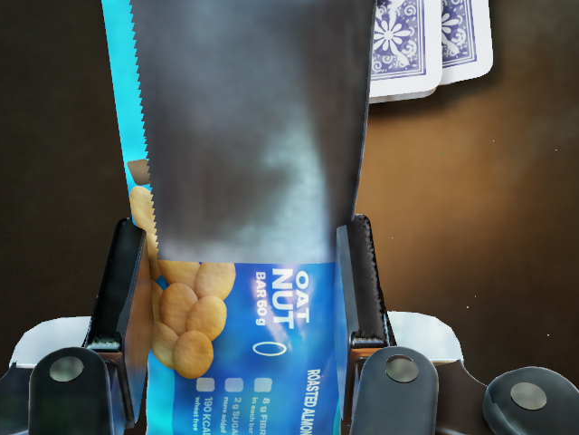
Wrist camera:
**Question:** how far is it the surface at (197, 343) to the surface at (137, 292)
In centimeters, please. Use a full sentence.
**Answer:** distance from the surface at (197, 343) to the surface at (137, 292) is roughly 2.6 centimeters

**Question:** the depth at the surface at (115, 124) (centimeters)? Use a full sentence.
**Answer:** The camera sees the surface at (115, 124) at a depth of 22.4 centimeters.

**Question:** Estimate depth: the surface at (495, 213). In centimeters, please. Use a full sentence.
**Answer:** Seen from the camera, the surface at (495, 213) lies at a depth of 24.0 centimeters.

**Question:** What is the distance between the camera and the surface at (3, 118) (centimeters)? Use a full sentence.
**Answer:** The range from the camera to the surface at (3, 118) is 22.2 centimeters.

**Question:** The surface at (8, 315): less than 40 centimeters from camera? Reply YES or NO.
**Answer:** YES

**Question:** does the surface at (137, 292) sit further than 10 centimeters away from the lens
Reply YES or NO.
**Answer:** YES

